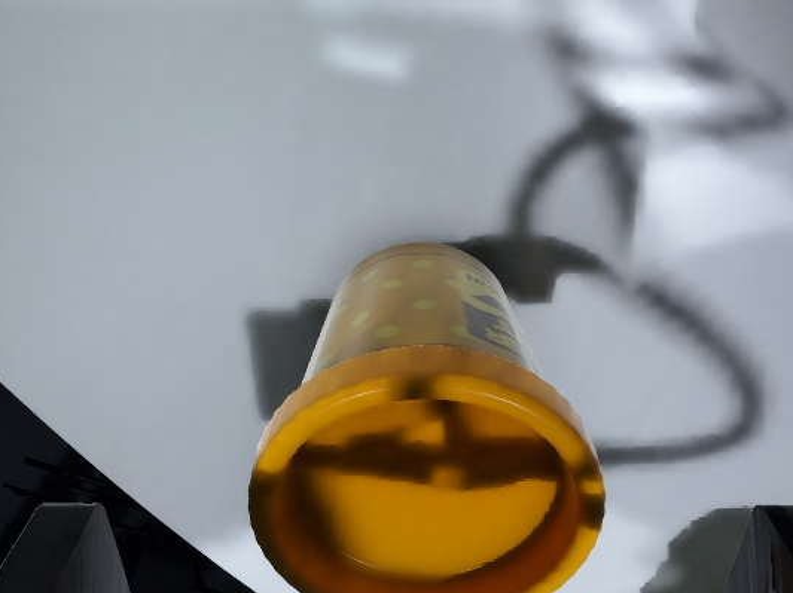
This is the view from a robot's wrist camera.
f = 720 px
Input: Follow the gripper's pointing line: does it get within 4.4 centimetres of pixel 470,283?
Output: yes
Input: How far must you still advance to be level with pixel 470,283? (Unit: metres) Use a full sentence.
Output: To be level with pixel 470,283, the gripper must still advance 0.036 metres.
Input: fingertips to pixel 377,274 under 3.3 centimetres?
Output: no
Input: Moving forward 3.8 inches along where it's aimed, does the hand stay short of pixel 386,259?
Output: no
